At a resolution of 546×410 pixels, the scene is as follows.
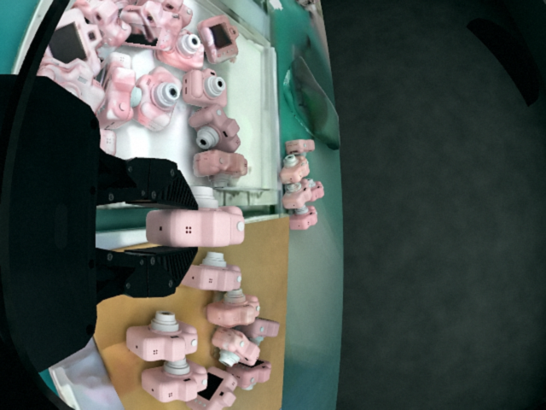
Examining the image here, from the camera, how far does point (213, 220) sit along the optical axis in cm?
19.2

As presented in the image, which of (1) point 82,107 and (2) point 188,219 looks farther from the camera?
(2) point 188,219

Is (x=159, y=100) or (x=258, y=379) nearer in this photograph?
(x=159, y=100)

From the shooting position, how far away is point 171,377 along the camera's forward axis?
257 mm

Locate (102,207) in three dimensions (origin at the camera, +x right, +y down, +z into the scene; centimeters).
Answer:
(-18.2, 0.3, 24.0)

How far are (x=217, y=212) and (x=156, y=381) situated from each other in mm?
224

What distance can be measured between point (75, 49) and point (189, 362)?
1.299 ft

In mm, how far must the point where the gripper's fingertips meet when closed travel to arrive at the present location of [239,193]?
245

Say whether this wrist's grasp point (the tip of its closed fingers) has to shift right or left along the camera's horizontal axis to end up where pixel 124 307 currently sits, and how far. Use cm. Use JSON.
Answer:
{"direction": "left", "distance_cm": 9.9}

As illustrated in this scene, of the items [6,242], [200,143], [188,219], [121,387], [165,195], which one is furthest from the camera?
[200,143]

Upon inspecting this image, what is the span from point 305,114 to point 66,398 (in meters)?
0.768

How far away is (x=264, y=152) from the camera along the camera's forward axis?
0.542m

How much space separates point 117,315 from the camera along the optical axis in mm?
247

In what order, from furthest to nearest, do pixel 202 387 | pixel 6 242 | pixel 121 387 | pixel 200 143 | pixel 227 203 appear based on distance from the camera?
pixel 227 203 > pixel 200 143 > pixel 202 387 > pixel 121 387 > pixel 6 242

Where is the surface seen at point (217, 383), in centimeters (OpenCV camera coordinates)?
(-8.2, 26.5, 32.1)

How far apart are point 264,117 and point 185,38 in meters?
0.266

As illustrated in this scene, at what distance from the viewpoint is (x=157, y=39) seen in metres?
0.262

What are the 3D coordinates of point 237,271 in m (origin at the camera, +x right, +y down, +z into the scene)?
(-0.050, 0.094, 0.363)

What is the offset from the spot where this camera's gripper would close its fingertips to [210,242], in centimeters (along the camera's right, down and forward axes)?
(2.7, 0.9, -1.5)

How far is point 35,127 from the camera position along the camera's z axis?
0.047 metres

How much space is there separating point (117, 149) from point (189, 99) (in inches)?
5.39

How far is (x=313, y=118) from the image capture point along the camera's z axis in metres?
0.710

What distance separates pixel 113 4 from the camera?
0.187 metres

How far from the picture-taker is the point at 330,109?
789 mm

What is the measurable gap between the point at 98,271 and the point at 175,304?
0.254 meters

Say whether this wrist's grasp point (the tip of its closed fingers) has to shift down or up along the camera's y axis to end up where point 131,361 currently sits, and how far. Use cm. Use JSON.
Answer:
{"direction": "down", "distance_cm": 17.4}
